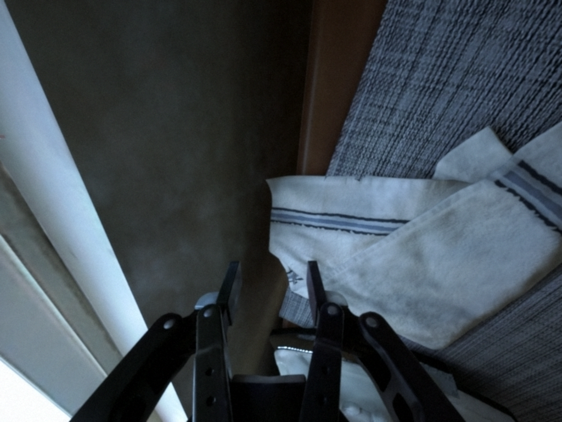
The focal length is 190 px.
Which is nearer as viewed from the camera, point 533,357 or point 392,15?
point 392,15

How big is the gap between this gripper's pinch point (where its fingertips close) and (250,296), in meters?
0.253

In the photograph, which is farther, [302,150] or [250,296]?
[250,296]

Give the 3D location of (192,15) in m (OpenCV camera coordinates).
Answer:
(-0.059, -0.129, 0.125)

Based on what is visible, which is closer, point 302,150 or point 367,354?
point 367,354

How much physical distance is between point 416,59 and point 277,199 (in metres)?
0.136

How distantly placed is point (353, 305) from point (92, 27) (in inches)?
10.65

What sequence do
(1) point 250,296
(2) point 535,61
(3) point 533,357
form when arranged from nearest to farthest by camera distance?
(2) point 535,61 → (3) point 533,357 → (1) point 250,296

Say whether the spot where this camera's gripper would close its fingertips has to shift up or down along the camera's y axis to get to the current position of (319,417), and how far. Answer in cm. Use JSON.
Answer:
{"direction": "down", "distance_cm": 2.2}

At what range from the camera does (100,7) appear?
0.273 feet

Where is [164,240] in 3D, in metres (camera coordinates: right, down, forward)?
(-0.088, 0.022, 0.144)

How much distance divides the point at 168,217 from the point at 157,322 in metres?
0.073

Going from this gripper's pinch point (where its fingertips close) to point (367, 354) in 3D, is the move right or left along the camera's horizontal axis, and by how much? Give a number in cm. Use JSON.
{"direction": "right", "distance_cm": 4.9}

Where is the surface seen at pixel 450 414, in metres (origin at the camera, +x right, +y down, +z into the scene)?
(0.057, 0.069, 0.064)

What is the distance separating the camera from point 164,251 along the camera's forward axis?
0.477 ft

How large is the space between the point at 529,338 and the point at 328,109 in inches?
10.19

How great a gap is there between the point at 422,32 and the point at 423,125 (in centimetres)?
5.0

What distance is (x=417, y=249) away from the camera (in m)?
0.157

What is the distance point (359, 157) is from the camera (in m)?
0.145

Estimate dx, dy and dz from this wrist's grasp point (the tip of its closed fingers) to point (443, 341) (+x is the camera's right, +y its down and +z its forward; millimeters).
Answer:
(163, 82, 36)

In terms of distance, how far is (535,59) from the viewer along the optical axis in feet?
0.329

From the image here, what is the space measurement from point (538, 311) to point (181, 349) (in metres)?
0.263

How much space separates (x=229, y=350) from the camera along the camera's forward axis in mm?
321

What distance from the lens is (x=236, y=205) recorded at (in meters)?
0.237

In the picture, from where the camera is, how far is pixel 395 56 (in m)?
0.115

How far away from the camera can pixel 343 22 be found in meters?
0.119

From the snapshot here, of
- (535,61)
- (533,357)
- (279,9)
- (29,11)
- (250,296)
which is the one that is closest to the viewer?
(29,11)
